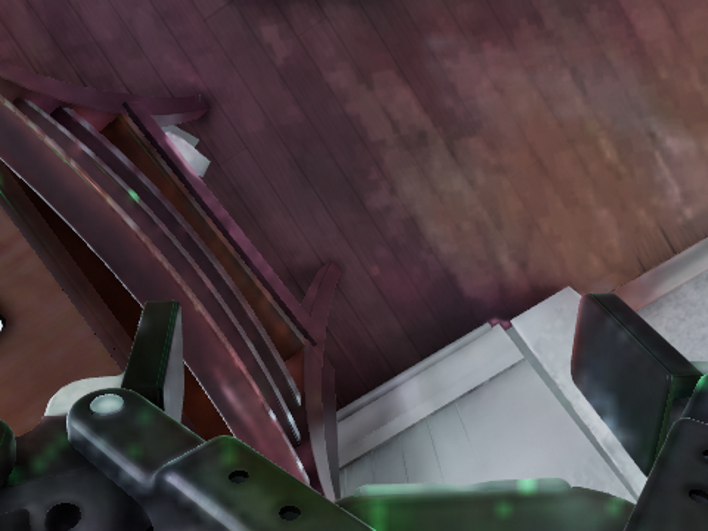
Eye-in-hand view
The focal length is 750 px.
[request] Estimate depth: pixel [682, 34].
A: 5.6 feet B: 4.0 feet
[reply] B
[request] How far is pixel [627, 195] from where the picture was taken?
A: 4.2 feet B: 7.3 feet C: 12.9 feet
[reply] A
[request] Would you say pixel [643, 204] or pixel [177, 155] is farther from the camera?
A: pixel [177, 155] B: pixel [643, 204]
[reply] B
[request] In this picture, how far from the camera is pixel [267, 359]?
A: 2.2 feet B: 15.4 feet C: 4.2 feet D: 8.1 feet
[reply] A
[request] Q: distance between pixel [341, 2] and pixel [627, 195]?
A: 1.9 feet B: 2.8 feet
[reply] A
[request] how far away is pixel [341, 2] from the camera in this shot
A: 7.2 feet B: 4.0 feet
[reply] B
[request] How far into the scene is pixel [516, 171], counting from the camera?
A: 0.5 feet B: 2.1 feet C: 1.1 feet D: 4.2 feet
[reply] D
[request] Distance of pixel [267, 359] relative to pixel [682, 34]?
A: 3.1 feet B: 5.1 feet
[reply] A
